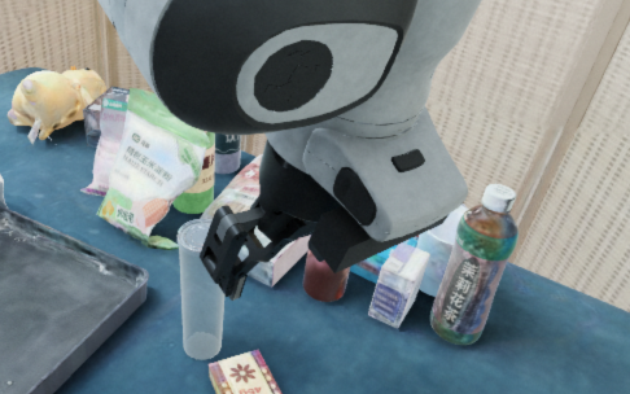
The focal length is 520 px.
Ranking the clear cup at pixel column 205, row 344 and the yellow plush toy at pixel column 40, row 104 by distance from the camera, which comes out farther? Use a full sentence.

Checking the clear cup at pixel column 205, row 344 against the yellow plush toy at pixel column 40, row 104, the farther from the camera turns out to be the yellow plush toy.

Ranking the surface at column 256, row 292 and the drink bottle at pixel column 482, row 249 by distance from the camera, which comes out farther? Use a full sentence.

Checking the surface at column 256, row 292 against the drink bottle at pixel column 482, row 249, the farther from the camera turns out to be the surface at column 256, row 292.

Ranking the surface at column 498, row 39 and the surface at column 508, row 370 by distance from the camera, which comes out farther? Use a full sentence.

Checking the surface at column 498, row 39 against the surface at column 508, row 370, the farther from the camera turns out to be the surface at column 498, row 39.

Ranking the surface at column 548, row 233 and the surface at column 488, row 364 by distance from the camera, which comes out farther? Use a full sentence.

Checking the surface at column 548, row 233 against the surface at column 488, row 364, the farther from the camera turns out to be the surface at column 548, row 233.

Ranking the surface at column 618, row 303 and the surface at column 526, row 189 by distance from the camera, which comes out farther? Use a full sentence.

Checking the surface at column 618, row 303 against the surface at column 526, row 189, the farther from the camera turns out to be the surface at column 526, row 189.

